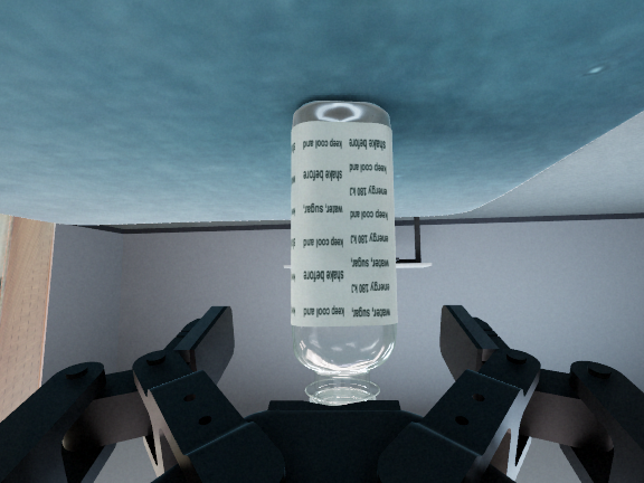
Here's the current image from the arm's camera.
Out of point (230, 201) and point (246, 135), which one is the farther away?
point (230, 201)
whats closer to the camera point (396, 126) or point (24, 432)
point (24, 432)
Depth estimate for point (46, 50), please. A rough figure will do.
6 inches
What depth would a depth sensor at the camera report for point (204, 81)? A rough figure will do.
7 inches
